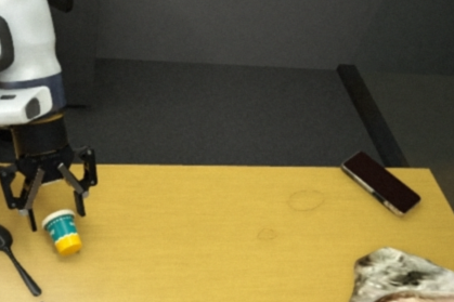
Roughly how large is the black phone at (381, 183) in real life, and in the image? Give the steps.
Actual size ≈ 15.0 cm
Opposite edges: (350, 157), (411, 209)
Size in the image = √((411 - 350)² + (209 - 157)²) = 80 px
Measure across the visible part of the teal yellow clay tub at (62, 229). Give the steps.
Actual size ≈ 5.9 cm
Opposite edges: (56, 217), (74, 252)
Size in the image = √((74 - 56)² + (252 - 217)²) = 39 px
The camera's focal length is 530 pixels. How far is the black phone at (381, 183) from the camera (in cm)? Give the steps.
Depth = focal length × actual size / size in the image = 530 × 15.0 / 80 = 99.4 cm
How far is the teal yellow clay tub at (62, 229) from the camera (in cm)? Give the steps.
Depth = focal length × actual size / size in the image = 530 × 5.9 / 39 = 80.2 cm
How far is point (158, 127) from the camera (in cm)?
246.4
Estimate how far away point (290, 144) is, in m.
2.553
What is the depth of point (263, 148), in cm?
250.0
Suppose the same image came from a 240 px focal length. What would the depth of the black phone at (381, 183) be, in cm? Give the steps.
Depth = focal length × actual size / size in the image = 240 × 15.0 / 80 = 45.0 cm
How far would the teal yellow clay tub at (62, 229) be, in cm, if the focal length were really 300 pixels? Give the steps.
Depth = focal length × actual size / size in the image = 300 × 5.9 / 39 = 45.4 cm
